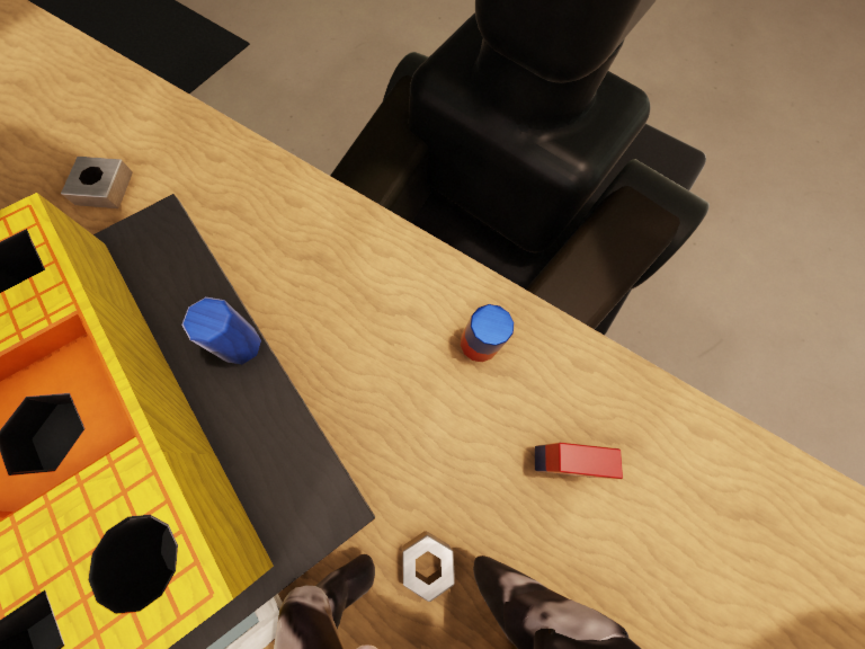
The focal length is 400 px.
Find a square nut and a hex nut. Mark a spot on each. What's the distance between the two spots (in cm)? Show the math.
Square nut: at (107, 189), depth: about 23.0 cm
Hex nut: at (411, 548), depth: about 17.0 cm
Gap across the image: about 24.7 cm
Depth gap = 23.0 - 17.0 = 6.0 cm
Distance = sqrt(gap across the image^2 + depth gap^2) = sqrt(24.7^2 + 6.0^2) = 25.4 cm
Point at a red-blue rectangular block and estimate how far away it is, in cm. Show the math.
Pixel: (605, 456)
Edges: (535, 455), (621, 465)
Size in the image = sqrt((621 - 535)^2 + (465 - 455)^2) = 87 px
Physical size: about 3.8 cm
Distance = focal length * physical size / size in the image = 400 * 3.8 / 87 = 17.5 cm
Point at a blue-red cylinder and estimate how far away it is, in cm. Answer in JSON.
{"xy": [491, 336], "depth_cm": 18.1}
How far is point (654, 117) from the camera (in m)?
1.26
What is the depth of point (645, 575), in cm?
17.8
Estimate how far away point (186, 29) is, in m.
1.37
